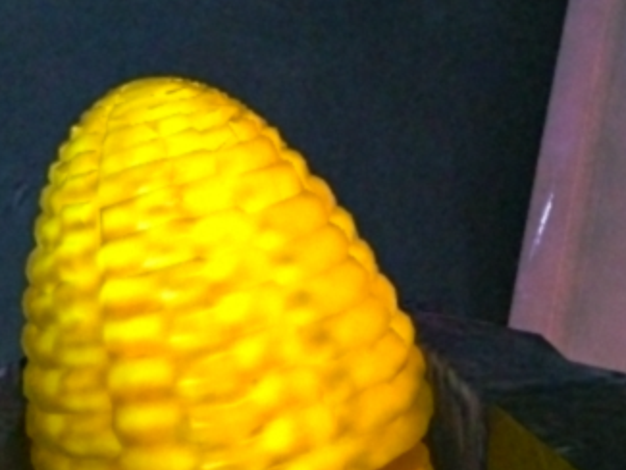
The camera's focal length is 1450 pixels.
**Question:** What's the camera's distance to the spot at (586, 74), in cm?
**Answer:** 24.2 centimeters

**Question:** What's the camera's distance to the spot at (185, 95), in cm?
**Answer:** 13.2 centimeters

**Question:** What's the camera's distance to the spot at (22, 399), in cm?
**Answer:** 14.1 centimeters

**Question:** What's the camera's distance to the spot at (97, 359), in cm?
**Answer:** 12.6 centimeters

**Question:** What's the camera's distance to the spot at (411, 91), in cm?
**Answer:** 25.1 centimeters

**Question:** What's the camera's distance to the spot at (472, 6), in cm?
**Answer:** 25.6 centimeters

**Question:** Depth to the spot at (486, 122), please. In cm, please.
**Answer:** 25.3 centimeters

